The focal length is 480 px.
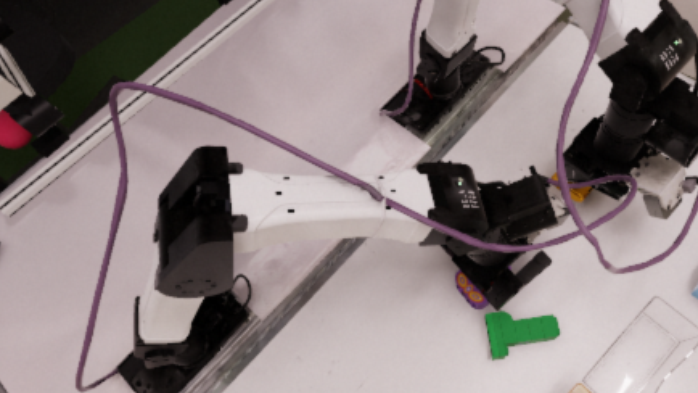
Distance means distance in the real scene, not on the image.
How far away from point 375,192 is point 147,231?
0.61m

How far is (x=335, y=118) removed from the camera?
3.018 ft

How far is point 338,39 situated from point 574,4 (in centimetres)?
59.3

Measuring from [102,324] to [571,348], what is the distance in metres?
0.75

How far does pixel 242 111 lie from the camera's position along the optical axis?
3.207ft

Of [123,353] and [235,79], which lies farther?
[235,79]

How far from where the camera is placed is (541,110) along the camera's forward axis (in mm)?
832

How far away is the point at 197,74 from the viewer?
3.435 ft

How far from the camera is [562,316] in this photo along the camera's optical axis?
26.07 inches

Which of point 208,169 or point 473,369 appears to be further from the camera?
point 473,369

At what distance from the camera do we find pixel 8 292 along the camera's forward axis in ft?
3.00

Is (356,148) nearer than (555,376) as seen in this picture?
No

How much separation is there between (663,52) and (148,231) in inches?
32.45

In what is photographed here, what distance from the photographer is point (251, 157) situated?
36.40 inches

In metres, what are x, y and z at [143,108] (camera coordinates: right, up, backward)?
(-0.389, 0.165, -1.038)

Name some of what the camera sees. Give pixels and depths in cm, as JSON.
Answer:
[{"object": "colourless clear container", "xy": [624, 361], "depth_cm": 60.8}]

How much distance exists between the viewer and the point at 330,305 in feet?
2.50

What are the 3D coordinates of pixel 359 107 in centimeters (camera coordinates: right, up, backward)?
(2.5, 16.4, -91.9)
